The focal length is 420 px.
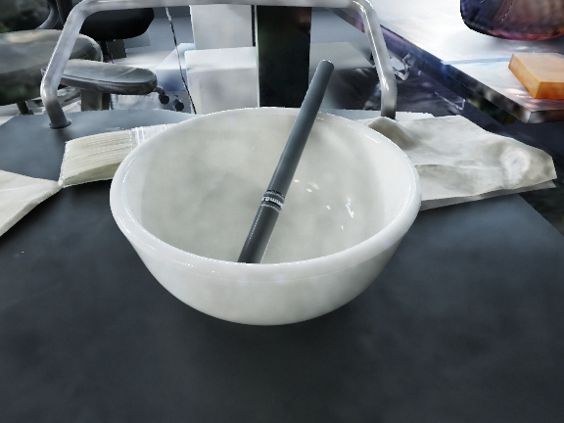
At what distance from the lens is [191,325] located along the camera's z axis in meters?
0.191

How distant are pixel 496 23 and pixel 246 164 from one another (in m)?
1.013

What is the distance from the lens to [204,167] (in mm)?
231

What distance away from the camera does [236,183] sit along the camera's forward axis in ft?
0.797

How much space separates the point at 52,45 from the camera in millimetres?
1292

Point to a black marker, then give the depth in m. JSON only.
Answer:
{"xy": [295, 148], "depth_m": 0.208}

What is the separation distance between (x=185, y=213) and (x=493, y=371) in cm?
16.1

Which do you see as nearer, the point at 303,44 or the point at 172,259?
the point at 172,259

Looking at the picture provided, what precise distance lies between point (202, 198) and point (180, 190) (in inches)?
0.58

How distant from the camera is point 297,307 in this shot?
0.485ft

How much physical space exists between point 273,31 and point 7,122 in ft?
3.261

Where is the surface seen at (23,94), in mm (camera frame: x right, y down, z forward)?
(-719, -326, 1140)

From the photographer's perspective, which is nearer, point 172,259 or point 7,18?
point 172,259

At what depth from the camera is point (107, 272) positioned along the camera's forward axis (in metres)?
0.217

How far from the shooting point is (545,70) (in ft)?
2.627

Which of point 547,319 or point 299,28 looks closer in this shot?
point 547,319

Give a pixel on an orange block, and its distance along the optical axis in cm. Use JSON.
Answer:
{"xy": [555, 74], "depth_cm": 78.3}

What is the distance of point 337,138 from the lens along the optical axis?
22.4 centimetres

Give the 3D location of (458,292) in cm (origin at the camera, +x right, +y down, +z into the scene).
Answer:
(8.8, 4.0, 21.0)
